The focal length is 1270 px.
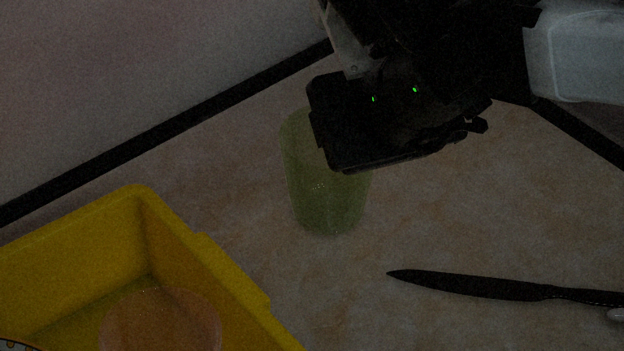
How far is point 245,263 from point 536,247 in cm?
24.9

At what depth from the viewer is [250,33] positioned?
1.280 metres

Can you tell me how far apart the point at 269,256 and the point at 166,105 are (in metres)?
0.237

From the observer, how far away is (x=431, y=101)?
2.520ft

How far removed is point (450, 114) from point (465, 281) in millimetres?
303

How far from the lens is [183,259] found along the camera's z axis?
972 mm

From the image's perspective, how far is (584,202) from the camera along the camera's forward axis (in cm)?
112.6

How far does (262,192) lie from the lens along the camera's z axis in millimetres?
1136

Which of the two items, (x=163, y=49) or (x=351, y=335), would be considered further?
(x=163, y=49)

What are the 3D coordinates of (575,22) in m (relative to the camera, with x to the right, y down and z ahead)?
(0.139, -0.081, 0.669)

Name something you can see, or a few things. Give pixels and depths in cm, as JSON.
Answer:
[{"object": "black knife", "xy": [498, 292], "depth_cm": 104.5}]

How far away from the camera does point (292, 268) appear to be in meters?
1.069

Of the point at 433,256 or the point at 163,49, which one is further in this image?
the point at 163,49

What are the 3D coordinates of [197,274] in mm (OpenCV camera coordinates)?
(-87, 75, 960)

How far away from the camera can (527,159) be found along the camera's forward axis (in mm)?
1167

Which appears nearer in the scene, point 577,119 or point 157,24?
point 157,24

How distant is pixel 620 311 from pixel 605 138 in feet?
0.927

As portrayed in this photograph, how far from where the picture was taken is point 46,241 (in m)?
0.961
